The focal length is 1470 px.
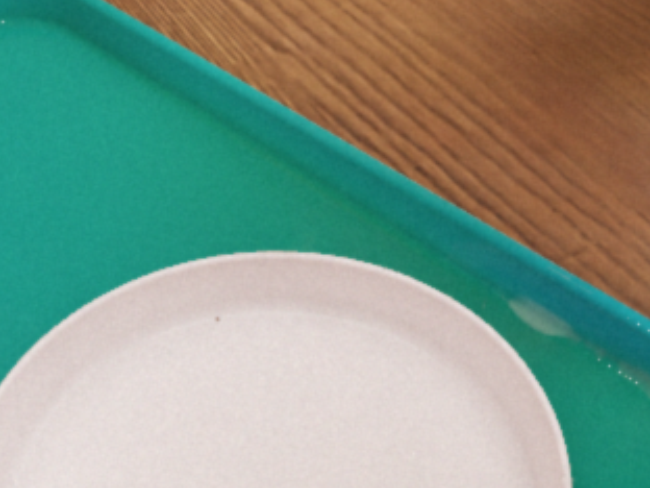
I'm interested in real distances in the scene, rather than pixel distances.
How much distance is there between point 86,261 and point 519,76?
21.7 cm

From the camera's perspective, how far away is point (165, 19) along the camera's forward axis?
686 mm

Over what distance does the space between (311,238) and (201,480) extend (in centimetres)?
13.4

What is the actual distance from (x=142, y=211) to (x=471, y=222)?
0.131 meters

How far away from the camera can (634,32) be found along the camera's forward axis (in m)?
0.681

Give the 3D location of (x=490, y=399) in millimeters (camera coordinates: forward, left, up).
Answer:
(489, -55, -51)

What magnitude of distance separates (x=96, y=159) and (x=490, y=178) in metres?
0.163

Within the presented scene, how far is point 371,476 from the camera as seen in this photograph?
1.545 feet

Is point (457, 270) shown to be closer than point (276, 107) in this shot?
Yes

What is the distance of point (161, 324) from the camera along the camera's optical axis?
51.4cm

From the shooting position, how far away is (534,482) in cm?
46.4

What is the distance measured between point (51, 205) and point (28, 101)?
0.069m

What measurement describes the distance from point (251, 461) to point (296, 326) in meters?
0.059

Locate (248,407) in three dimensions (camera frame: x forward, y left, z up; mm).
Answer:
(491, 25, -54)

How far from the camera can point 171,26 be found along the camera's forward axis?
683mm

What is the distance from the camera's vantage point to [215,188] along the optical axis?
596 mm

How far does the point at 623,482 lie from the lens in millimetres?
492

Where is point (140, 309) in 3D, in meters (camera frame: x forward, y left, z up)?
(0.509, 0.064, -0.022)

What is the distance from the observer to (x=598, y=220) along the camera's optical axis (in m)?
0.588
